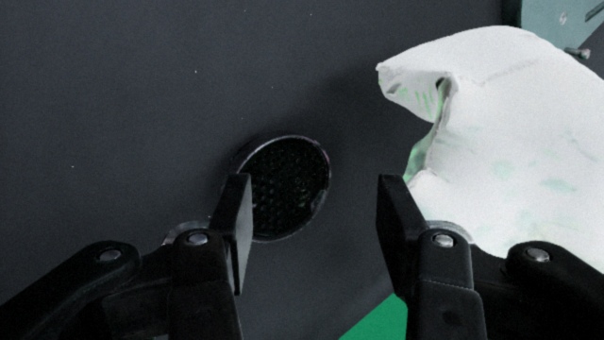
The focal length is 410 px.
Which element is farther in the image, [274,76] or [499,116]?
[274,76]

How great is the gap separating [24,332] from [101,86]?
8.04 inches

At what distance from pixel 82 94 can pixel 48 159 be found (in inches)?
1.74

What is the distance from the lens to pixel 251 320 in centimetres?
39.9

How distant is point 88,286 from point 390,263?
0.259 ft

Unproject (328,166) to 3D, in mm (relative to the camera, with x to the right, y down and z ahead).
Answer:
(21, -3, 320)

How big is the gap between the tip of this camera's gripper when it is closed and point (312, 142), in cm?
16.0

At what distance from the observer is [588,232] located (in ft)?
0.629

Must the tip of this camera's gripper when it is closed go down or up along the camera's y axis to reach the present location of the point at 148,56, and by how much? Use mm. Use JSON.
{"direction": "up", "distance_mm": 79}

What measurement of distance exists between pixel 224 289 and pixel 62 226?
239 millimetres

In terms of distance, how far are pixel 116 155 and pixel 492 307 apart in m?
0.241

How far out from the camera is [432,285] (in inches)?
2.89

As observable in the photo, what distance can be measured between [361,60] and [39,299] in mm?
306

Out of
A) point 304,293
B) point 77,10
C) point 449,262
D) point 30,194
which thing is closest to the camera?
point 449,262

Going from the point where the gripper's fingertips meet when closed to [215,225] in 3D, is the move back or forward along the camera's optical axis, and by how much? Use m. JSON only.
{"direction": "back", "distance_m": 0.039}

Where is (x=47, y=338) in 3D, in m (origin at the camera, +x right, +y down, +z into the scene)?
(-0.045, 0.030, 0.073)

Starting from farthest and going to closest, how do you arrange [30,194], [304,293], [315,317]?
[315,317] → [304,293] → [30,194]

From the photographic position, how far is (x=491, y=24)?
16.19 inches

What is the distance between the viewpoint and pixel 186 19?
0.254 metres

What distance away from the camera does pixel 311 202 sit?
33.9 cm

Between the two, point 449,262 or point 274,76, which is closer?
point 449,262

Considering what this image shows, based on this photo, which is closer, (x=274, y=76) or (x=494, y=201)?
(x=494, y=201)

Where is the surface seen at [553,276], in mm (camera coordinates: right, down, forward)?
(51, 21, 82)

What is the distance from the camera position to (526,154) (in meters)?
0.198

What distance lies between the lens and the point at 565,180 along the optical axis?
0.194 m

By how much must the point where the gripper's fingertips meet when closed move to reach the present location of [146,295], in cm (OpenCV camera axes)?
(-3.8, 1.8, -5.4)

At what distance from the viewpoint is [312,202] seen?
339 millimetres
